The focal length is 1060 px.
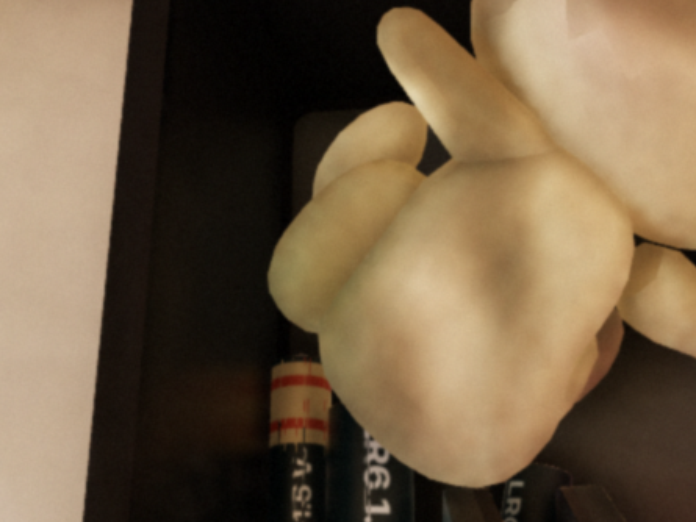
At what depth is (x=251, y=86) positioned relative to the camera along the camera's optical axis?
192mm

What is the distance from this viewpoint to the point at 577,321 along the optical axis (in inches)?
5.37

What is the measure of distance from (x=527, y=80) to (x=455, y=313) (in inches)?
1.32

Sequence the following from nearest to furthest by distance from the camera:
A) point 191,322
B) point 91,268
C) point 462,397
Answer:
point 462,397
point 191,322
point 91,268

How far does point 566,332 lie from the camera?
13.6cm

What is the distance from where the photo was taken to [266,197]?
19.3 centimetres

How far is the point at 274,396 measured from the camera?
0.583 ft

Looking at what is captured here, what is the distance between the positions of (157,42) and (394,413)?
6.8 centimetres

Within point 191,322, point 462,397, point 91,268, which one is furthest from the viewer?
point 91,268

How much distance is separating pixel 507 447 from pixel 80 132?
0.122 metres

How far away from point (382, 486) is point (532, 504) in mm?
23

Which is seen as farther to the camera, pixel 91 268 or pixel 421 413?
pixel 91 268

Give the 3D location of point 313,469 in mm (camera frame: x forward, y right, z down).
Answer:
(171, -6, 33)

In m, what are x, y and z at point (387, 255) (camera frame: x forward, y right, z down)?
(0.138, 0.005, -0.001)

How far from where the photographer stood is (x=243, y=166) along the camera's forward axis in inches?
7.23

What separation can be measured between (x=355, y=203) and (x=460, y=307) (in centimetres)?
2.2

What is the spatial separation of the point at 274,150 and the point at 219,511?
0.072 meters

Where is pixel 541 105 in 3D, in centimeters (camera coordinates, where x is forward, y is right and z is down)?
(14.1, 2.6, -2.1)

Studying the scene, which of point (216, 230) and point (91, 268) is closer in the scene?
point (216, 230)

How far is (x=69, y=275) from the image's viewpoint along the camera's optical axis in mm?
204

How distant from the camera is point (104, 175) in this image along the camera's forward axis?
212 millimetres

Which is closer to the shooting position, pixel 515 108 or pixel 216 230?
pixel 515 108

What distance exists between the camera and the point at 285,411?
17.5 centimetres
